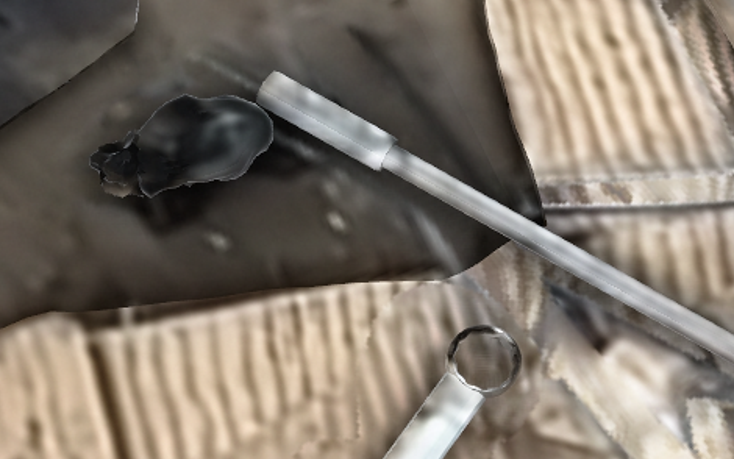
Say the depth of the slim ring spanner seen at (453, 411). (in cm) approximately 36.9 cm
More than 100 cm between the camera and the surface at (61, 63)? Return a boolean. false
How far from the camera would you say the surface at (728, 50) is, in cm? approximately 40.7 cm
Quick one: depth of the surface at (122, 153), in cm? approximately 38.0 cm
Depth estimate for the surface at (658, 411), please. (in cm) approximately 37.9 cm
What depth would a depth sensor at the camera report for the surface at (66, 24), in cm? approximately 41.2 cm
Does the surface at (683, 320) fall at a range of less than 50 cm from the camera? Return a boolean. true
At what distance from the camera does the surface at (319, 247) appear, in cm? approximately 39.4 cm
